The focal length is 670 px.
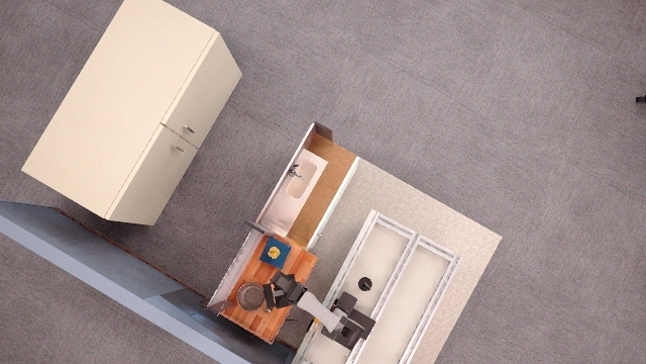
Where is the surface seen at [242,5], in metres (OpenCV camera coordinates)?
(-0.424, -0.930, 3.531)

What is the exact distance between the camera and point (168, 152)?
297.6 cm

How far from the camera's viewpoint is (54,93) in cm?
350.9

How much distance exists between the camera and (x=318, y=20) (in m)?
3.513

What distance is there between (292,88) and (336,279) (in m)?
1.132

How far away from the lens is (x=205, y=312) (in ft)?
9.794

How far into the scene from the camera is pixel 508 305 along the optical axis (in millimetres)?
3346

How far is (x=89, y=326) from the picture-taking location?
3386 millimetres

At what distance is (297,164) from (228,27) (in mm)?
1127

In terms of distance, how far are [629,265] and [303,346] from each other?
172.9cm

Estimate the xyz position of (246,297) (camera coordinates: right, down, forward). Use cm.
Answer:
(-32.1, 48.8, 282.2)

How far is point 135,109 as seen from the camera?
2.753 meters

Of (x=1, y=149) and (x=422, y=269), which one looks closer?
(x=422, y=269)

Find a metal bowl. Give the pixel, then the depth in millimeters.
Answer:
[245, 297], 2822 millimeters

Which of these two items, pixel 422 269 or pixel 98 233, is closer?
pixel 422 269

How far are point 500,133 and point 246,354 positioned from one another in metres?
1.713

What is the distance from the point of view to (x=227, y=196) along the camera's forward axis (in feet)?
11.265
